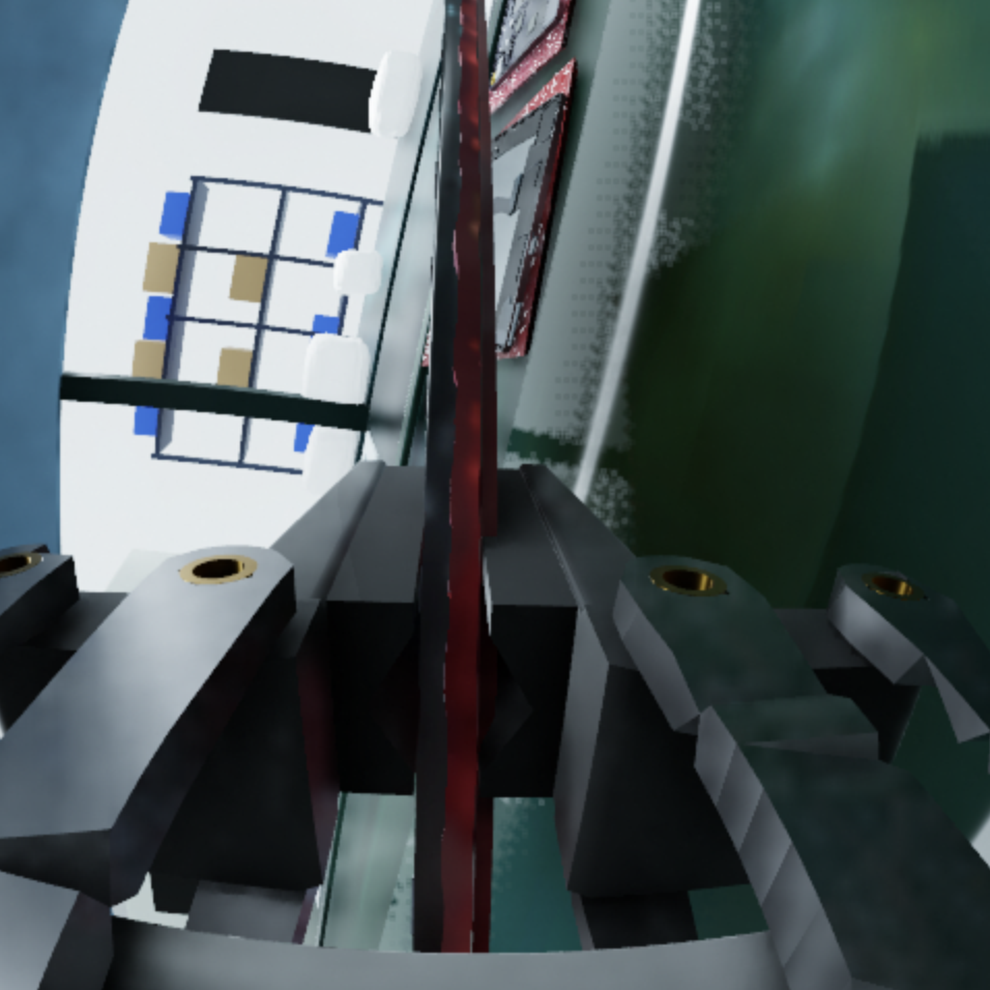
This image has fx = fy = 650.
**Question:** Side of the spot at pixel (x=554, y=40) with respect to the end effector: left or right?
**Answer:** right

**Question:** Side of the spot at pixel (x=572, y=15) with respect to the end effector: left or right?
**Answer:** right

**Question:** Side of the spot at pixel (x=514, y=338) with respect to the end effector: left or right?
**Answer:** right

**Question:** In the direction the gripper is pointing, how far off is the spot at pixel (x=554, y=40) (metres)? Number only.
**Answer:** 0.343

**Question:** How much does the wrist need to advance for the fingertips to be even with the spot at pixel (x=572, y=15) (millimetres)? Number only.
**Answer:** 321

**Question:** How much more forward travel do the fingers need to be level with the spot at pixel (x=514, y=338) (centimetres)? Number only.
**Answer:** 28.8

